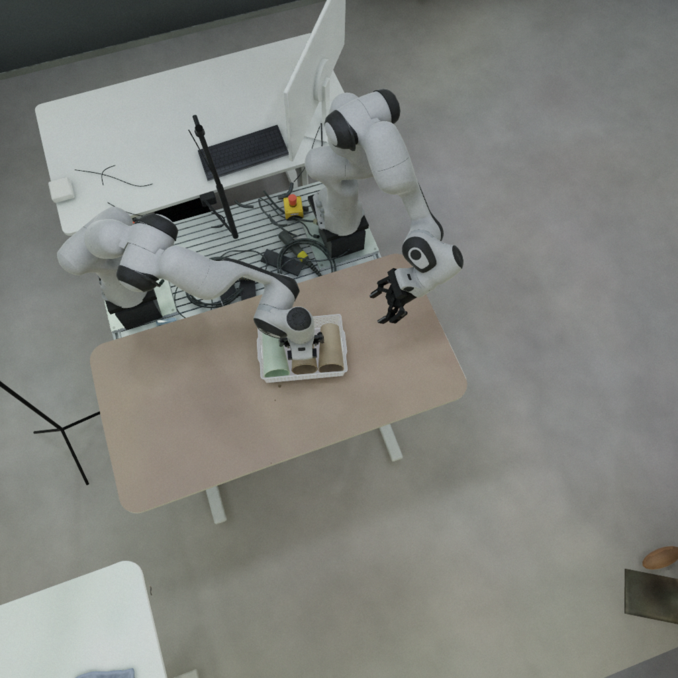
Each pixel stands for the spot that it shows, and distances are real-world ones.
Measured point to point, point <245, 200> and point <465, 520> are 207 cm apart.
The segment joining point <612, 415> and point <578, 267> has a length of 83 cm.
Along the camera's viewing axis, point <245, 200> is 349 cm out.
